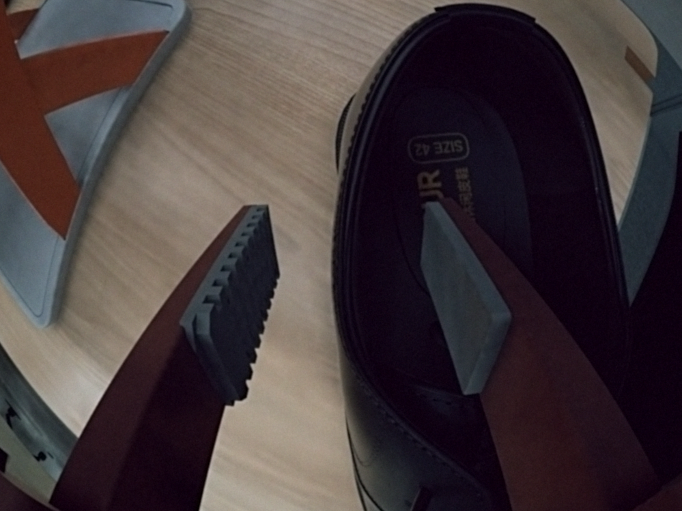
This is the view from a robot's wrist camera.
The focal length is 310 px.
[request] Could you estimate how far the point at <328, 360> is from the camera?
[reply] 0.155 metres
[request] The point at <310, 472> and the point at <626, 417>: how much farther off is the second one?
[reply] 0.466 metres
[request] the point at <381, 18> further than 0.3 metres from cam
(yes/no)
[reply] no
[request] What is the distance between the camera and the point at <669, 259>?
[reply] 0.711 metres
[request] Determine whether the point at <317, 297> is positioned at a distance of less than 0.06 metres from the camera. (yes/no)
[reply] no
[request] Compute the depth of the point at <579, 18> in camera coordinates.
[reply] 0.135 metres
